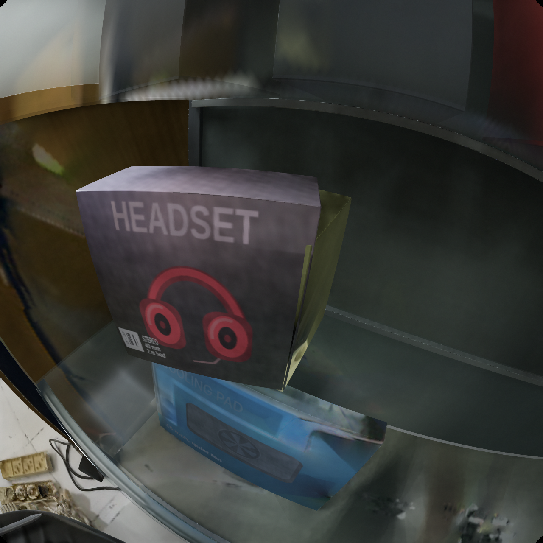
I need to know if the headset box near 221,244 is closer than 300 mm to the camera. Yes or no?
Yes.

Give me the depth of the cream rectangular block near 42,457.
350 mm.

Can you see whether pixel 446,314 or pixel 470,265 is farther from the camera?
Pixel 446,314.

I'm wondering how far the headset box near 221,244 is from the cream rectangular block near 42,457.
748 mm.

How far off is pixel 379,230 from whoever took this picture?
331 mm.

Looking at this photo, is pixel 292,258 or pixel 375,130 farther from where the picture was taken?
Pixel 375,130.

How far is pixel 354,135 away from pixel 446,314?
290 mm.

